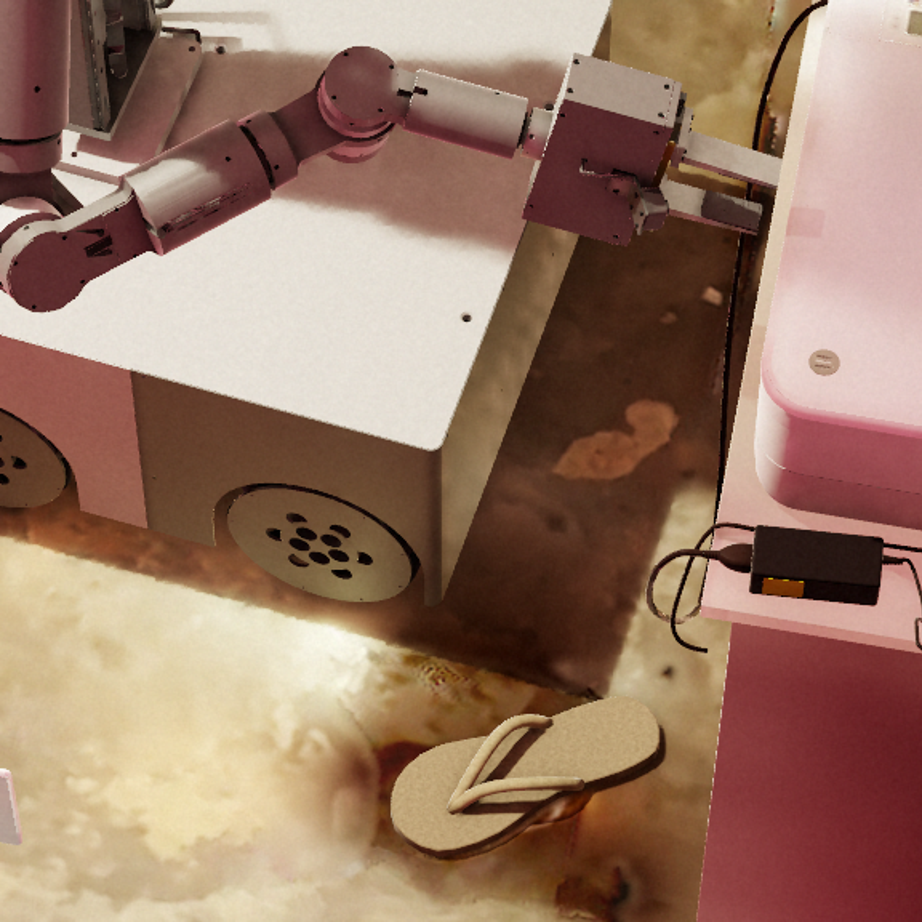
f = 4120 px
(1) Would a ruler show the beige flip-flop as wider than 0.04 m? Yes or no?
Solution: Yes
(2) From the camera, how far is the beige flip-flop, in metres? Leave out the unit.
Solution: 3.77
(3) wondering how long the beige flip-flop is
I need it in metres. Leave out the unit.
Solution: 0.26
